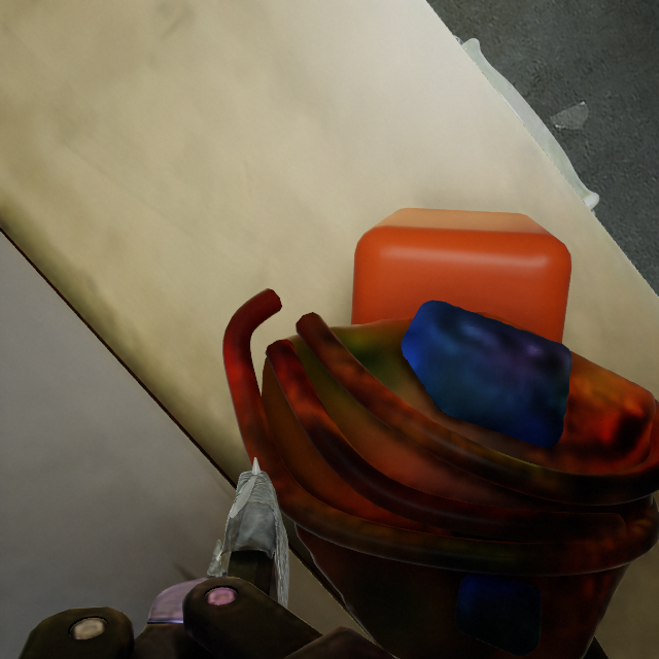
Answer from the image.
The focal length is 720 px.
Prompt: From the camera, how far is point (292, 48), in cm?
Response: 27 cm

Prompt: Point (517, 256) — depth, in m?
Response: 0.18 m

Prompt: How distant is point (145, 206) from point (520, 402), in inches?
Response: 8 in

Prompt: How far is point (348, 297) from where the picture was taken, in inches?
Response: 11 in

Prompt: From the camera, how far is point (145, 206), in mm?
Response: 294 mm

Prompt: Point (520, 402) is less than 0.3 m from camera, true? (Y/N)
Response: Y

